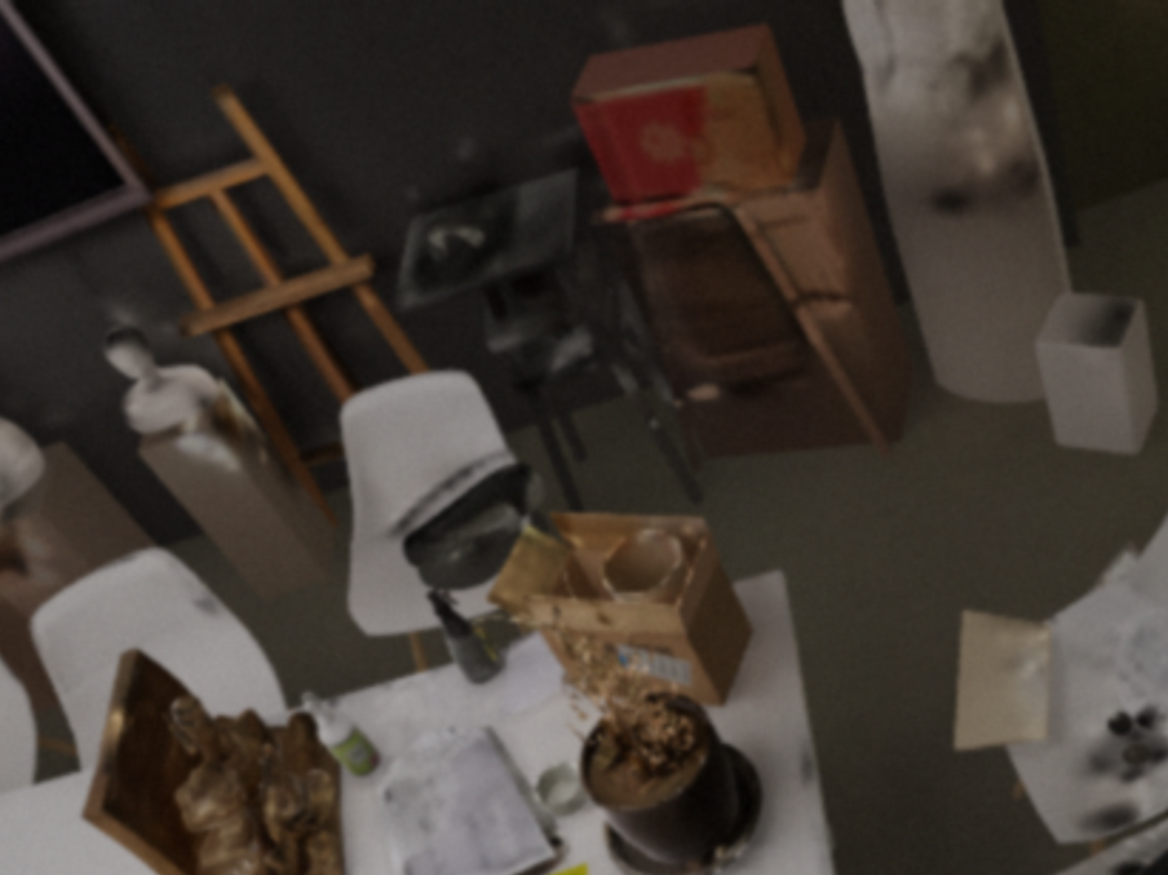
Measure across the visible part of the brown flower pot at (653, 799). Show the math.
Real size ~ 19.6 cm
Edge pixels: (578, 758), (687, 698)
Size in pixels = sqrt((687 - 578)**2 + (758 - 698)**2) = 124 px
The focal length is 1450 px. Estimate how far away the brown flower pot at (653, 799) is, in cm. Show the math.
Depth = focal length * real size / size in pixels = 1450 * 19.6 / 124 = 229.2 cm
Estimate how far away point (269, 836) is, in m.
2.516
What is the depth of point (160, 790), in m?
2.465
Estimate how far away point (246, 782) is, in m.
2.540
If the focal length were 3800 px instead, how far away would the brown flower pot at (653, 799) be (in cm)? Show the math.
Depth = focal length * real size / size in pixels = 3800 * 19.6 / 124 = 600.6 cm
